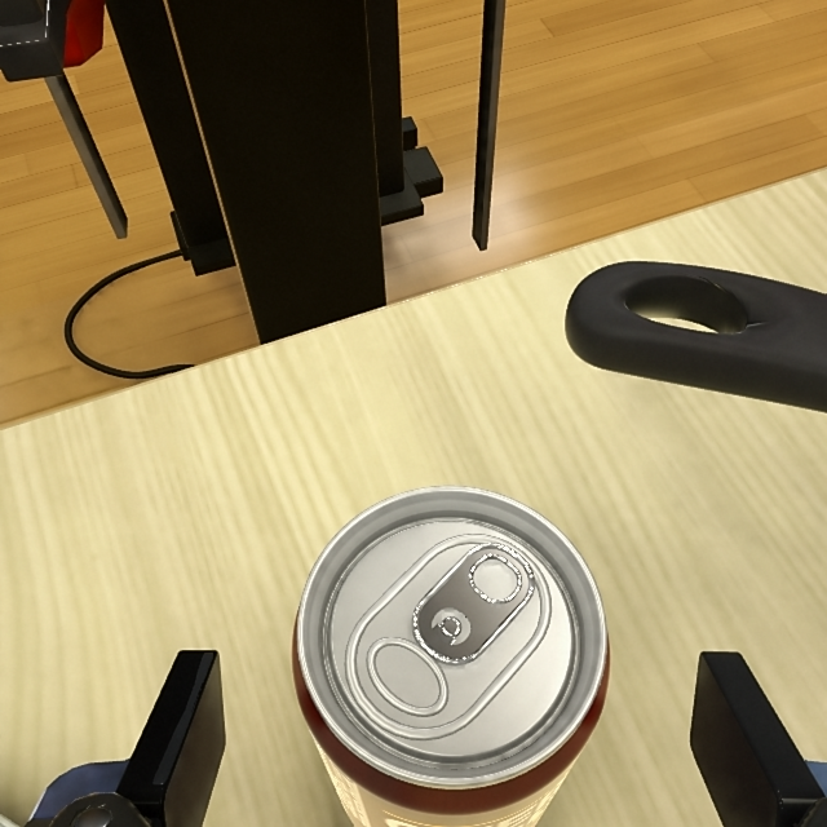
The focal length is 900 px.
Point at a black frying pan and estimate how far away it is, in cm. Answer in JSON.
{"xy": [774, 315], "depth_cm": 21.0}
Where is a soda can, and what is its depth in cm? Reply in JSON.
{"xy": [429, 638], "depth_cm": 15.4}
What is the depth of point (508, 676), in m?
0.15
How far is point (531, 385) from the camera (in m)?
0.31
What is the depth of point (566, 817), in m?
0.23
